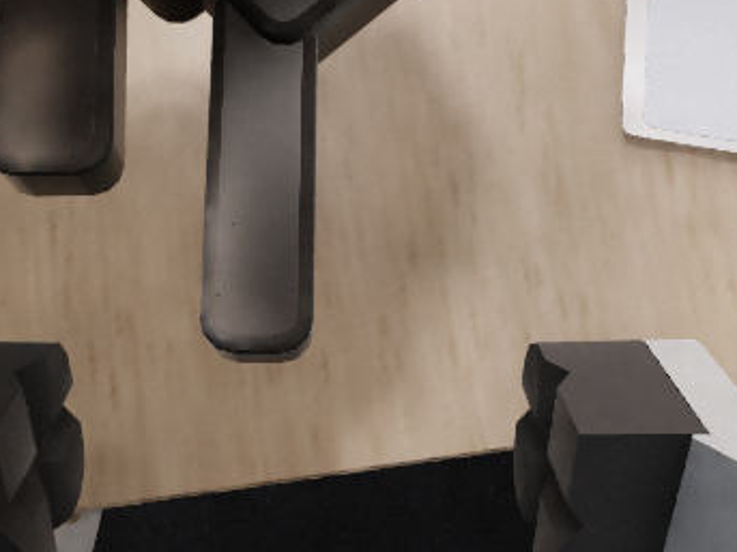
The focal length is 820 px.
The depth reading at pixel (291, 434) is 6in.
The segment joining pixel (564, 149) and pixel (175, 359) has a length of 4in.
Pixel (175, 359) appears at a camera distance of 6in.
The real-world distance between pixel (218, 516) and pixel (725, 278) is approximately 31in.
